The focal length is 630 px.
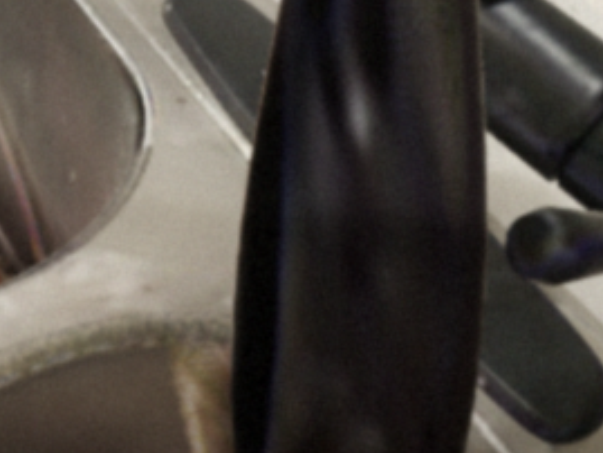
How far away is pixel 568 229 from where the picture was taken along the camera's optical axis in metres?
0.110

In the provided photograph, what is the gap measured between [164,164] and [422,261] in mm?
164

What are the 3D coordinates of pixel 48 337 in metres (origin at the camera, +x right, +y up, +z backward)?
(-0.069, -0.031, -0.179)

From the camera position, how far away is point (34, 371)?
17.8 cm

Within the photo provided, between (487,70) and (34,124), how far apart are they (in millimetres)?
274

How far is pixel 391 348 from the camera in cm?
9.3

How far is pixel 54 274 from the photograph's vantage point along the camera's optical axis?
193 millimetres

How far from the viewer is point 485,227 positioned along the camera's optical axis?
95mm

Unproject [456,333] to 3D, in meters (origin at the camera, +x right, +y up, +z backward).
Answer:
(0.024, -0.016, -0.095)

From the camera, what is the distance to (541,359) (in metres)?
0.211

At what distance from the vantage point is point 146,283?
200 mm

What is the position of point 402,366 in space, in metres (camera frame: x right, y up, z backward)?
(0.015, -0.021, -0.094)

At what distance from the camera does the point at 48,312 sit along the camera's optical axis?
0.184 meters

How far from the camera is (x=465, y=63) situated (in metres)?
0.087
